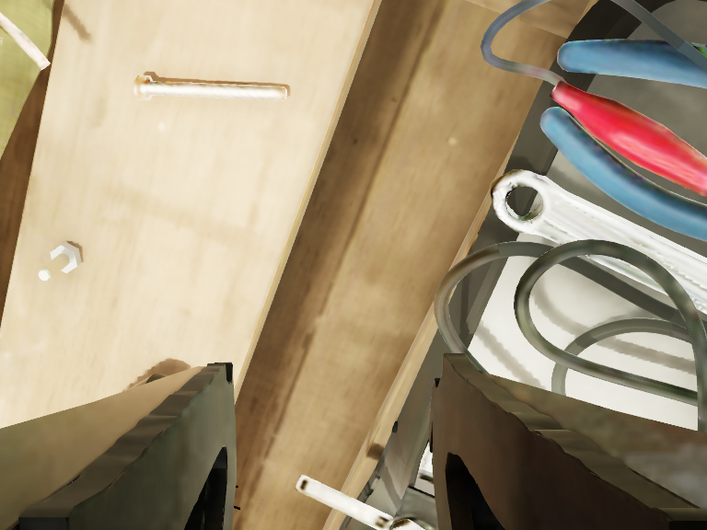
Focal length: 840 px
> Can you tell me whether the short bolt at (66, 262) or the blue handled pliers at (612, 172) is closer to the camera?
the blue handled pliers
> What's the distance to pixel (180, 411) from the camera position, in centimeters?
roughly 6.6 cm
> Range to pixel (551, 330), in centimeters?
roughly 27.2 cm
> How far is pixel (101, 409) from where the picture was taken, in centimeters?
roughly 6.9 cm
> Any idea how far the short bolt at (66, 262) is from the long screw at (268, 92), in centimeters?
roughly 9.8 cm
